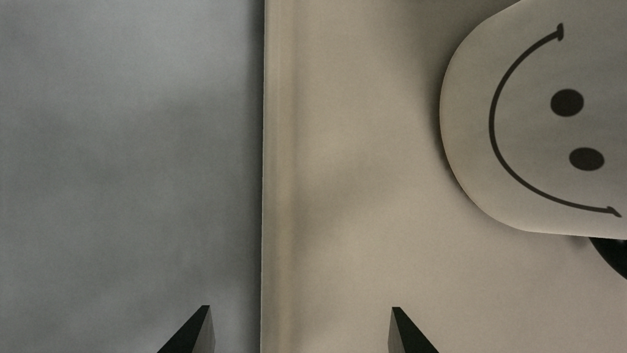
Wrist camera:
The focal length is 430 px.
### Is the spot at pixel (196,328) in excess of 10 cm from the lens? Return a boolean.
false

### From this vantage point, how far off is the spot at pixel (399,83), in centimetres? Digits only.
13.2

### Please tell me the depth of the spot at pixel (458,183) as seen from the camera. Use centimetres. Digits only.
13.6

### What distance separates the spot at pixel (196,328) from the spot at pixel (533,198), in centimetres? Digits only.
8.7

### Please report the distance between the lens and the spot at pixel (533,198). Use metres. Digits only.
0.111

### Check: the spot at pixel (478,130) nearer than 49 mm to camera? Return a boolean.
false

